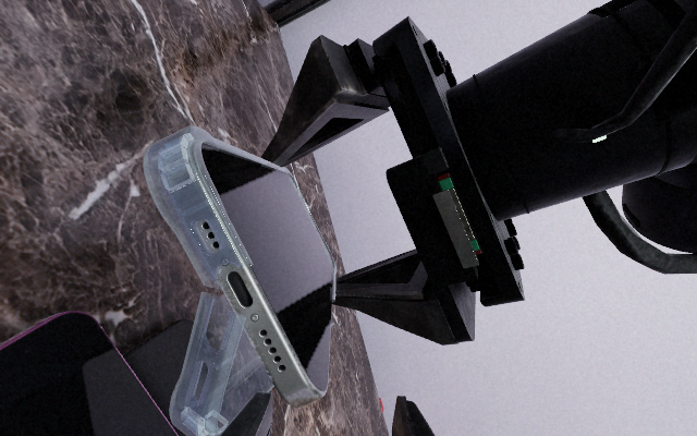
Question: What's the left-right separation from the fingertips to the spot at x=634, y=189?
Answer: right: 132 millimetres

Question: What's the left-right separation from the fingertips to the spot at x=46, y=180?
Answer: left: 151 millimetres

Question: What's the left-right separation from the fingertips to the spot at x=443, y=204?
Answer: right: 35 millimetres

